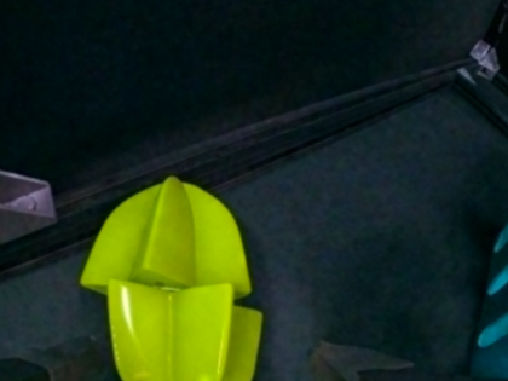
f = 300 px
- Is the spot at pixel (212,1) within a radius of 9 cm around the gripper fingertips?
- No
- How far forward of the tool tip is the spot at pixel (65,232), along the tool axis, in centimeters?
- 3.0 cm
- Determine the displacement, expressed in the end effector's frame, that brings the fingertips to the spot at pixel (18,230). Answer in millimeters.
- 73 mm left / 31 mm up / 19 mm forward
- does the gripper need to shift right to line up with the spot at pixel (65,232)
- No
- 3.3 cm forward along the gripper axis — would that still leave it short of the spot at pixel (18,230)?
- No
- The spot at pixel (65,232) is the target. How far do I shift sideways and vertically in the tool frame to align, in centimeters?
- 5.7 cm left / 2.8 cm up
